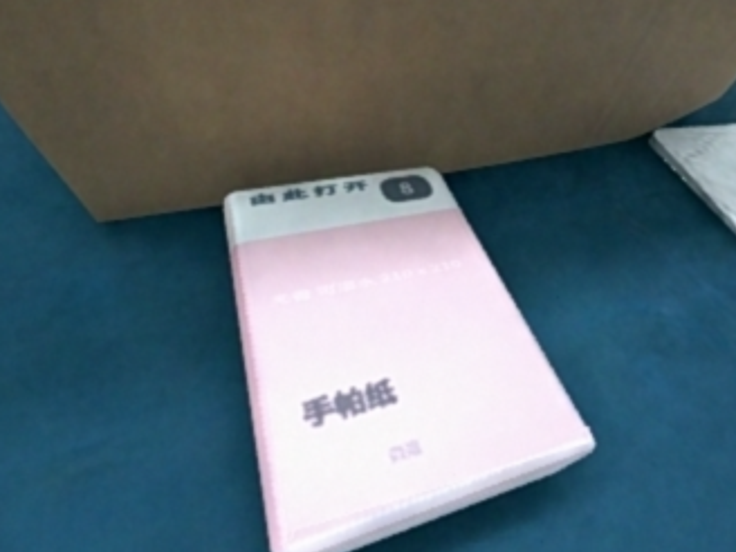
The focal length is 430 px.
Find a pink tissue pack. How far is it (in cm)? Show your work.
Pixel: (429, 414)
Endpoints: (246, 383), (537, 343)
Span in pixels = √((537 - 246)² + (383 - 343)²) = 294 px
Real span ≈ 5.2 cm
Depth = focal length · real span / span in pixels = 430 · 5.2 / 294 = 7.6 cm
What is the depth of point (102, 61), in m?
0.080
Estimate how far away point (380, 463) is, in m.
0.064
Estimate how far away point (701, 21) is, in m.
0.126
